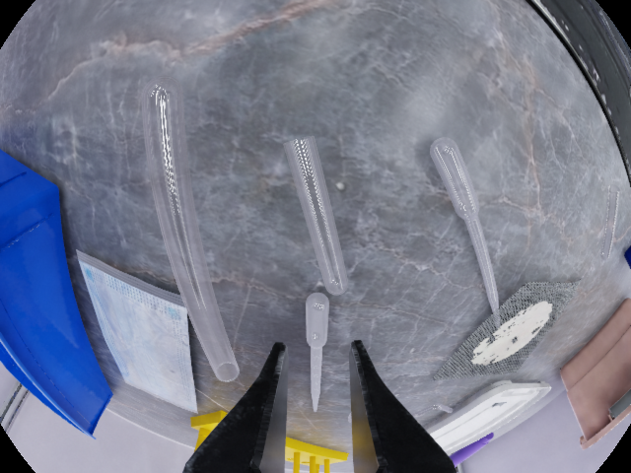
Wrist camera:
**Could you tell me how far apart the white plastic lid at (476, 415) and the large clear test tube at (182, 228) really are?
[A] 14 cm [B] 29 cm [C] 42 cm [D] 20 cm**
[C] 42 cm

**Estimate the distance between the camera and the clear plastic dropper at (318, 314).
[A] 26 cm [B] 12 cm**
[B] 12 cm

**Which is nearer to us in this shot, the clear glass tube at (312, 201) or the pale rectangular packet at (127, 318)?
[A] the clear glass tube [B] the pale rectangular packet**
[A] the clear glass tube

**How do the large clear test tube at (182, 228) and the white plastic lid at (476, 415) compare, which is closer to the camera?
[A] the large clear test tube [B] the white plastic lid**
[A] the large clear test tube

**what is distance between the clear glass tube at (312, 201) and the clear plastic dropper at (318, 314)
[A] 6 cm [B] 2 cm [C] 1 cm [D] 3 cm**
[A] 6 cm

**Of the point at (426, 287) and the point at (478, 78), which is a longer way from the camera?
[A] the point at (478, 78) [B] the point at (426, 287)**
[B] the point at (426, 287)

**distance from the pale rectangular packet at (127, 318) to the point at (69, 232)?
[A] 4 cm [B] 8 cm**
[B] 8 cm

